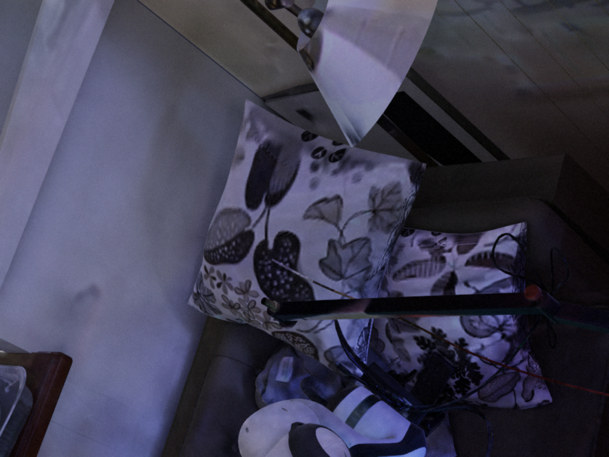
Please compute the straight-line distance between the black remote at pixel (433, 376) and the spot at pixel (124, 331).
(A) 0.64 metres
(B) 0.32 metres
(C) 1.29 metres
A
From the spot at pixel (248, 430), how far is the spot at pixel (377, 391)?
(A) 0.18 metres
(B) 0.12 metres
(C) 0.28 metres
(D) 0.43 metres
D
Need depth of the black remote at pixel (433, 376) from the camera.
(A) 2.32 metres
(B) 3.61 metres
A
